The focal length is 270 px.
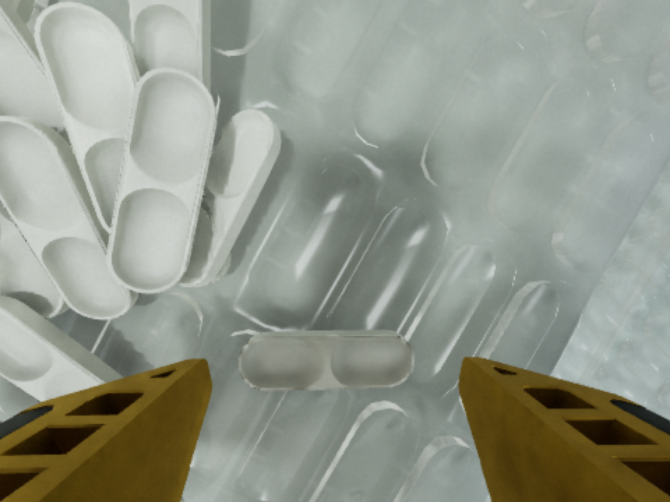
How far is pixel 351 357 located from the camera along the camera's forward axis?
0.103 metres

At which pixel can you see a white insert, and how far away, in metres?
[286, 353], 0.102 metres

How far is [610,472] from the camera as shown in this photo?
4.1cm

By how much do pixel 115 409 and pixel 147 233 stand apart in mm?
46

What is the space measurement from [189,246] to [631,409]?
11.5 cm

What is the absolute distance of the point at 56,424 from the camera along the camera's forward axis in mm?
54

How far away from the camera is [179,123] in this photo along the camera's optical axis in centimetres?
8.0

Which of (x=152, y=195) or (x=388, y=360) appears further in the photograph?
(x=388, y=360)

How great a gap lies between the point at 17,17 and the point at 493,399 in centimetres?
16.7

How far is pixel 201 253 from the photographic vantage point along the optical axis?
9.6 centimetres

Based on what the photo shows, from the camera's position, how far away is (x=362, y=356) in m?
0.103

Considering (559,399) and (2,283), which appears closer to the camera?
(559,399)

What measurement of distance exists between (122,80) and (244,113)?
1.32 inches

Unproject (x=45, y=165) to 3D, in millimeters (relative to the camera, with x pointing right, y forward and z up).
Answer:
(-82, 79, 24)

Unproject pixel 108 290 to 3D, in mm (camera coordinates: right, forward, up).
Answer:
(-78, 96, -14)

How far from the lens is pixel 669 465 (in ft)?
0.143

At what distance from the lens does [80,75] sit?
77 millimetres
